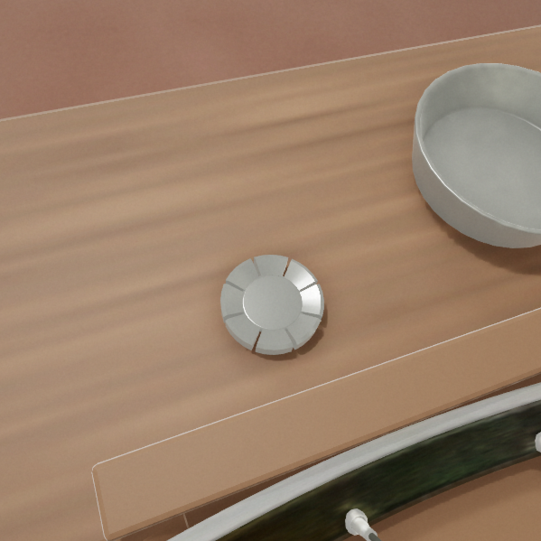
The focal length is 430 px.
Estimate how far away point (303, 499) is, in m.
0.13
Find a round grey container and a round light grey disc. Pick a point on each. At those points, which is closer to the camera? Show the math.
Round grey container: at (489, 163), depth ≈ 21.0 cm
Round light grey disc: at (300, 301), depth ≈ 17.1 cm
Comparison: 17.1 < 21.0
Answer: round light grey disc
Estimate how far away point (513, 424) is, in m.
0.14
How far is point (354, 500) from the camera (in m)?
0.13
